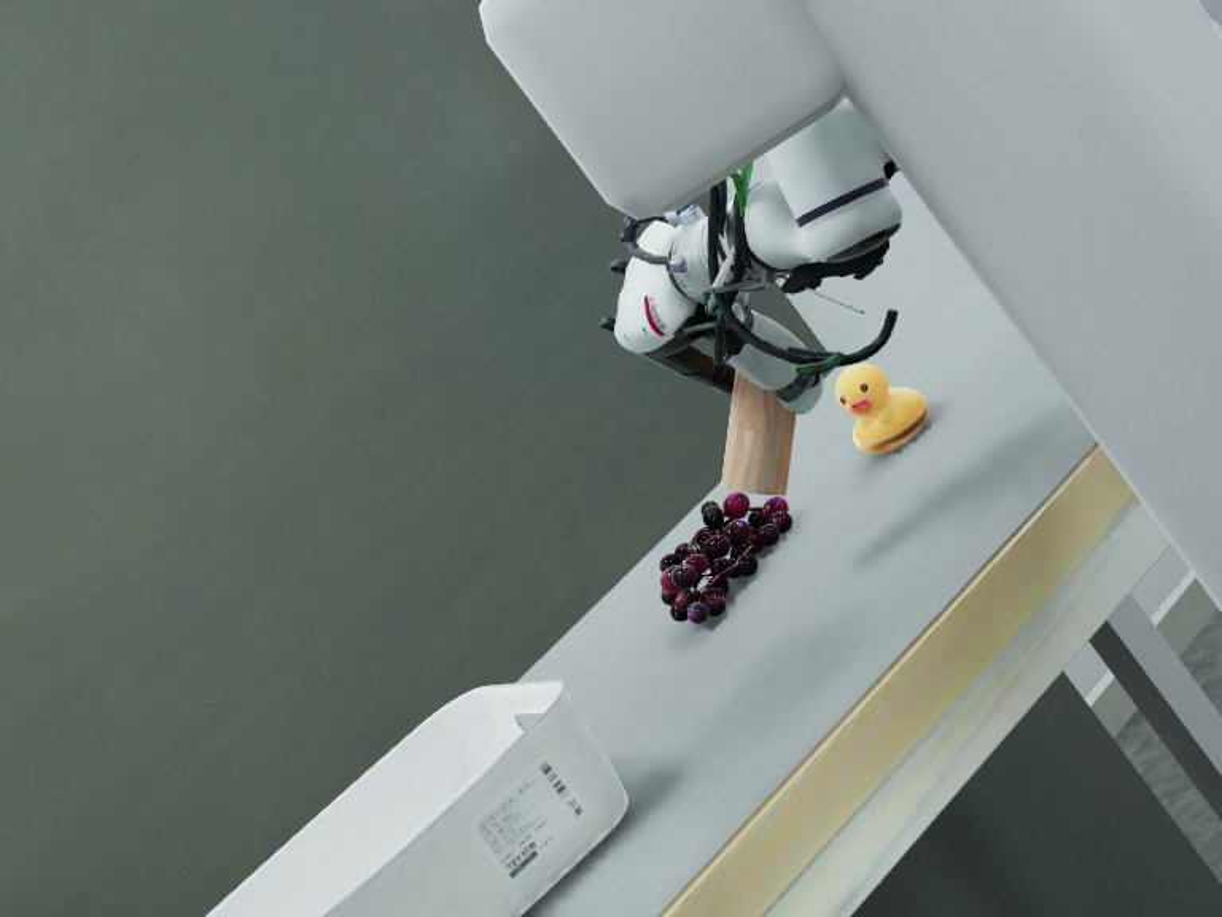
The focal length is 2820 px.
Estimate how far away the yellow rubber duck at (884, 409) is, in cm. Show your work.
Real size ≈ 6.8 cm
Opposite edges: (865, 363), (900, 445)
Size in the image = √((900 - 865)² + (445 - 363)²) = 89 px
Depth = focal length × real size / size in the image = 2820 × 6.8 / 89 = 215.5 cm
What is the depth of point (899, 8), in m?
1.239
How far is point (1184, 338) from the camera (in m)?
1.254
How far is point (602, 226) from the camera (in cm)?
267.6
